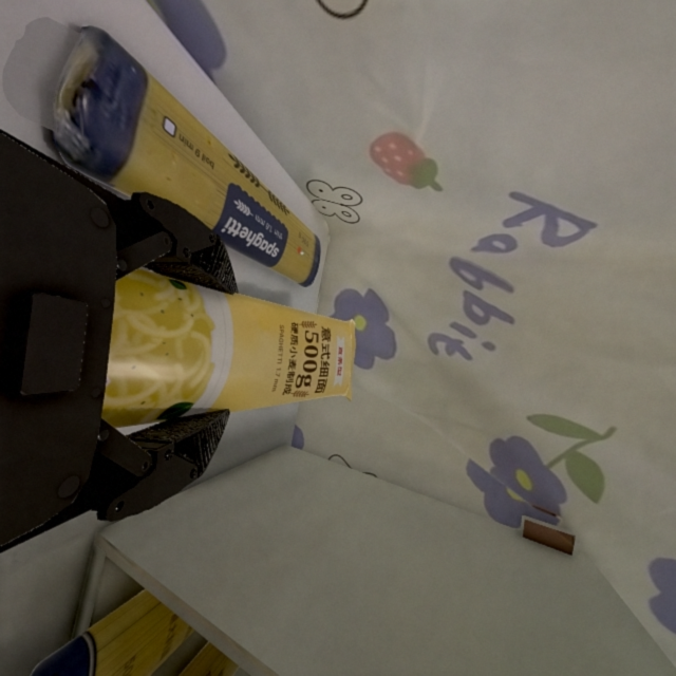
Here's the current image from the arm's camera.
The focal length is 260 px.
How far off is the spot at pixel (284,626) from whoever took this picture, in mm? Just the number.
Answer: 156
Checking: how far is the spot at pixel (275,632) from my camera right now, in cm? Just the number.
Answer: 15.3
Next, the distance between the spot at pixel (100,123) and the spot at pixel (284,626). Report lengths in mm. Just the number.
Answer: 309
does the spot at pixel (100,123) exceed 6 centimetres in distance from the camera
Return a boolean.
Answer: True
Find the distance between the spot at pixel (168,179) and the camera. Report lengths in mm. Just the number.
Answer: 176
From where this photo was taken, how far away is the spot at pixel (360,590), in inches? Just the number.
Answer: 7.5
